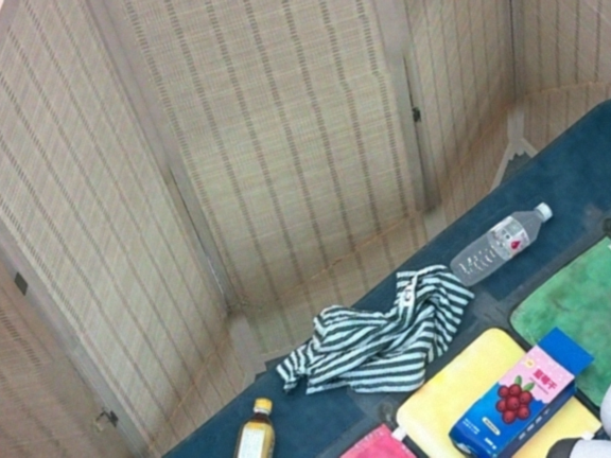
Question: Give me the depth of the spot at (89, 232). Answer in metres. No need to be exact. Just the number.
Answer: 2.4

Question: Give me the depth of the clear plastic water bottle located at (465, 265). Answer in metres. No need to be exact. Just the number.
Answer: 2.7

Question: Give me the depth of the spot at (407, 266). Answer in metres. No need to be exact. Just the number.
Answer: 2.8

